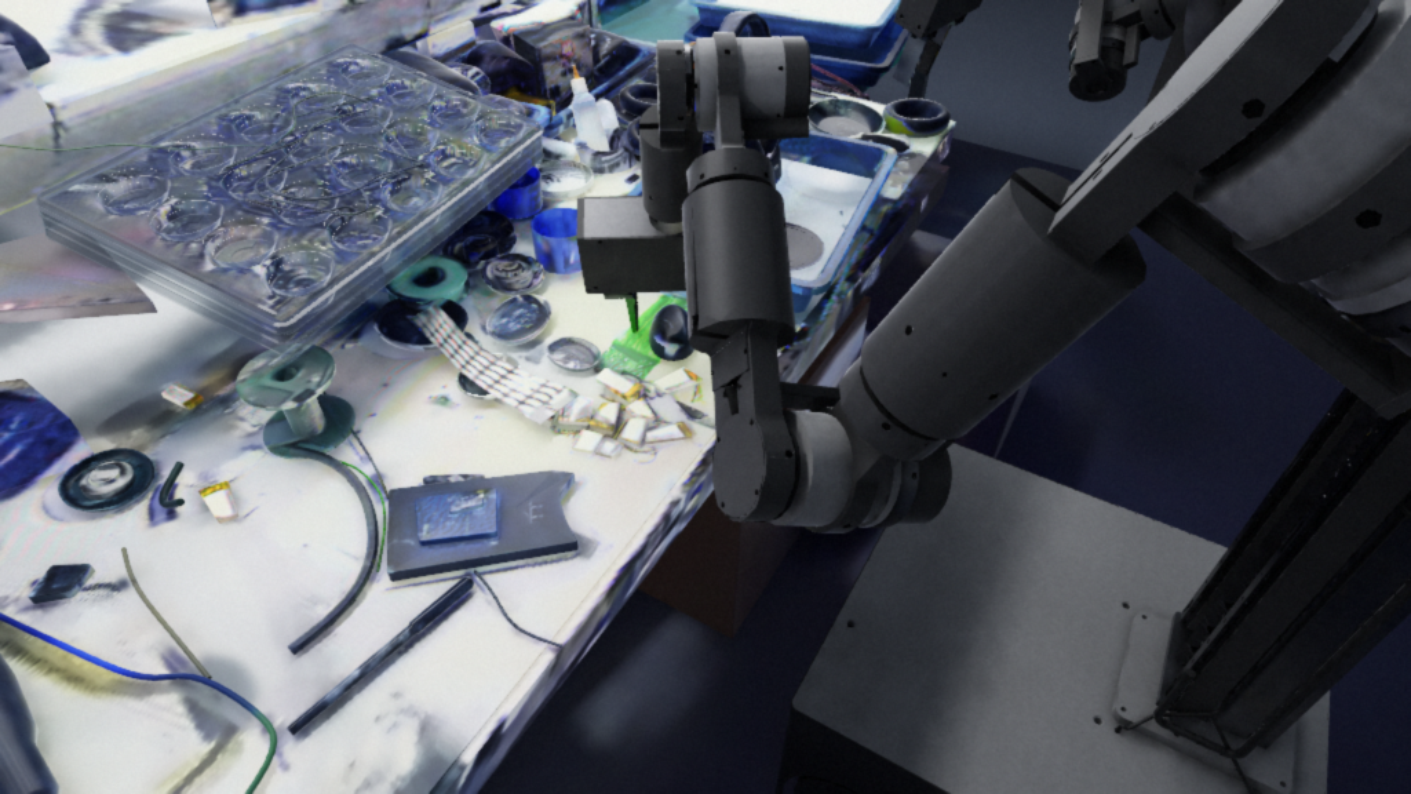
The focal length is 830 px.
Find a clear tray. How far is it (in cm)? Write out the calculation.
Pixel: (234, 201)
Opposite edges: (110, 245), (535, 120)
Apparent size = √((535 - 110)² + (245 - 120)²) = 443 px
Real size ≈ 41.8 cm
Depth = focal length · real size / apparent size = 830 · 41.8 / 443 = 78.3 cm
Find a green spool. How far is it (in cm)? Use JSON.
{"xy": [323, 429], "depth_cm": 73.8}
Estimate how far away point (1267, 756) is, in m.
0.960
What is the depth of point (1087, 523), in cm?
122.7
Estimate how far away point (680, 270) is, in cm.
72.8
